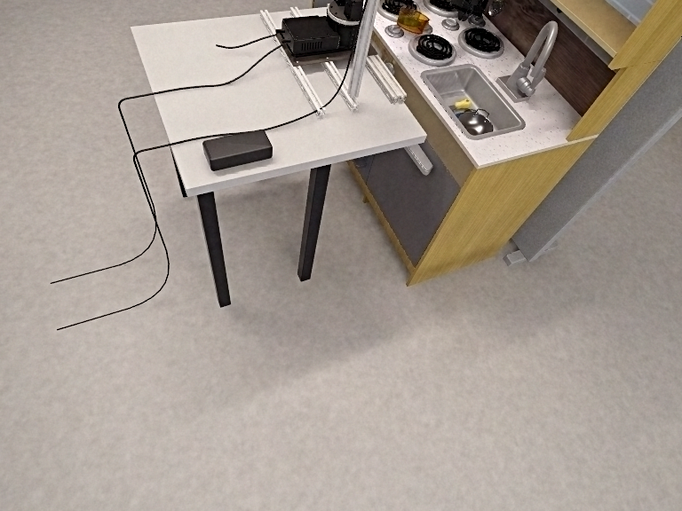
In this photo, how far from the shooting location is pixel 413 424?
1.264 metres

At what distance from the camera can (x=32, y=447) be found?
1.097 m

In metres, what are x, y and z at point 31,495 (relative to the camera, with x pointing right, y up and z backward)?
(-0.743, -0.576, -1.046)

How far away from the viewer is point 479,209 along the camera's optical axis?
3.948 ft

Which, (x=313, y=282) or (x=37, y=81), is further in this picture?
(x=37, y=81)

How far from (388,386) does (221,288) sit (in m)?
0.575

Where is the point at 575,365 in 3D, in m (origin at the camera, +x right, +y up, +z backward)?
(0.776, -0.365, -1.439)

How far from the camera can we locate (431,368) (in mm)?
1361

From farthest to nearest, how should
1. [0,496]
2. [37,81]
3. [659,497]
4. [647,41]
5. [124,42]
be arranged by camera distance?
[124,42]
[37,81]
[659,497]
[0,496]
[647,41]

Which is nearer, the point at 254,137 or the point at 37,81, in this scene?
the point at 254,137

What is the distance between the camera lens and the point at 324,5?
150.1cm

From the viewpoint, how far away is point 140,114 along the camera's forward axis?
1738 millimetres

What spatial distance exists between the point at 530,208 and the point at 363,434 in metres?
0.850

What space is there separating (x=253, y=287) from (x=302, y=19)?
0.790m

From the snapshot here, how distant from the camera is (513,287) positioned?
5.138 ft

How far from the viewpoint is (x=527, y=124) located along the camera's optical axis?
1096mm

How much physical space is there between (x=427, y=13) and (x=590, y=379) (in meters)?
1.264
